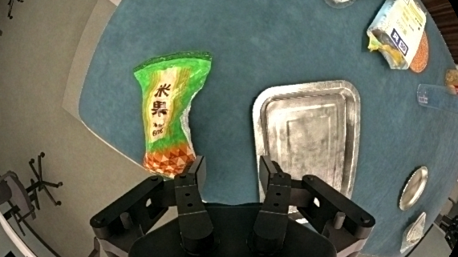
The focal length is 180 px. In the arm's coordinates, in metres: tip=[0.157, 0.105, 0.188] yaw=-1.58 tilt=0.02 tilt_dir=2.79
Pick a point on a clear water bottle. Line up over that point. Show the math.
Clear water bottle: at (423, 99)
Going straight down, the gripper lands at: (232, 132)
Gap right in the image ≈ 0.425 m
Gap up in the image ≈ 0.073 m
Image right, in the arm's axes = (cos(yaw), sin(yaw)) = (cos(-1.58), sin(-1.58)) = (-0.009, -1.000)
Image up, in the arm's axes = (-sin(yaw), cos(yaw)) = (1.000, -0.009)
Move = gap right × image right + gap up × image up = 0.425 × (-0.009, -1.000) + 0.073 × (1.000, -0.009) = (0.069, -0.426) m
Goal = tip + move = (0.157, 0.105) + (0.069, -0.426) = (0.226, -0.321) m
Distance to move = √(0.069² + (-0.426)²) = 0.432 m
Already lined up (within 0.02 m)? 0.432 ≥ 0.02, so no
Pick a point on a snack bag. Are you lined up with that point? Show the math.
Snack bag: at (164, 101)
Going straight down, the gripper lands at: (232, 132)
Gap right in the image ≈ -0.075 m
Gap up in the image ≈ 0.056 m
Image right, in the arm's axes = (cos(yaw), sin(yaw)) = (cos(-1.58), sin(-1.58)) = (-0.009, -1.000)
Image up, in the arm's axes = (-sin(yaw), cos(yaw)) = (1.000, -0.009)
Move = gap right × image right + gap up × image up = -0.075 × (-0.009, -1.000) + 0.056 × (1.000, -0.009) = (0.057, 0.074) m
Goal = tip + move = (0.157, 0.105) + (0.057, 0.074) = (0.214, 0.179) m
Distance to move = √(0.057² + 0.074²) = 0.093 m
Lined up (within 0.02 m)? 0.093 ≥ 0.02, so no
